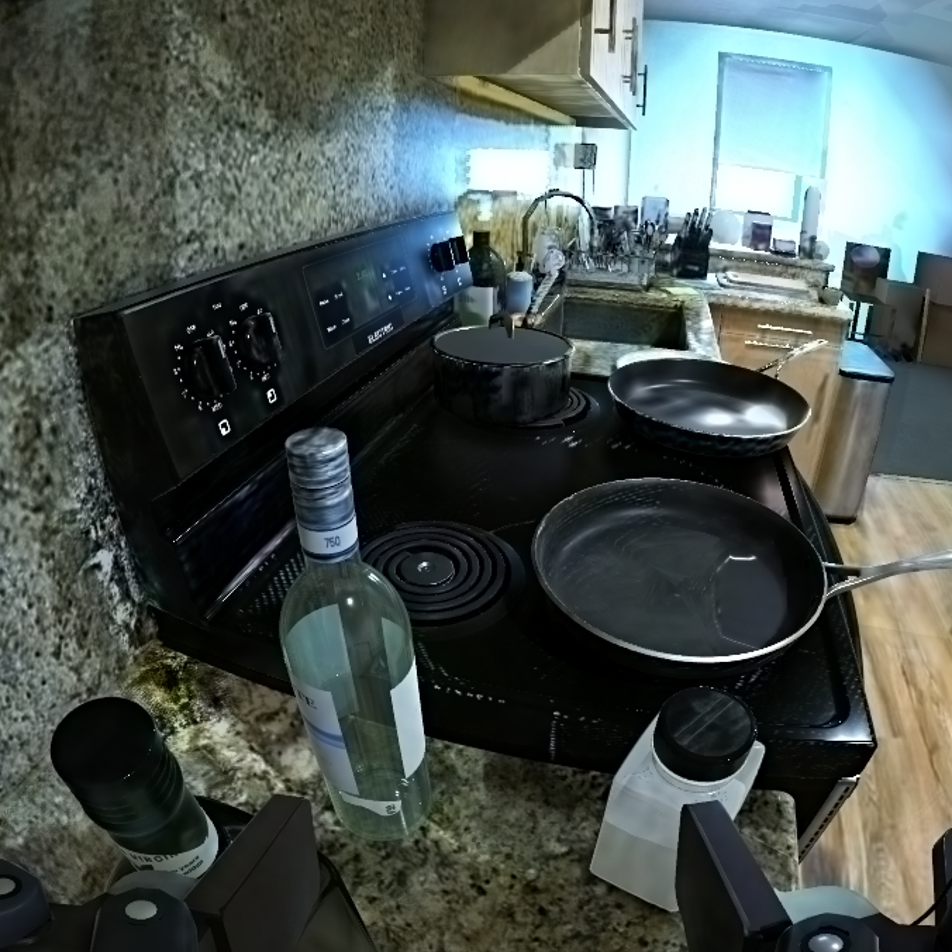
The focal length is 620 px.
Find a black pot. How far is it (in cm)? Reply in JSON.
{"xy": [490, 389], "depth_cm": 85.4}
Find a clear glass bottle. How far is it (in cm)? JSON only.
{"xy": [344, 620], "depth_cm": 28.9}
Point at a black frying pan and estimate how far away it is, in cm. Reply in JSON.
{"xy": [704, 423], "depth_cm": 91.1}
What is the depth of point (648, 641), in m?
0.489
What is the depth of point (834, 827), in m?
1.133
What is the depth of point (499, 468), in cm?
79.0
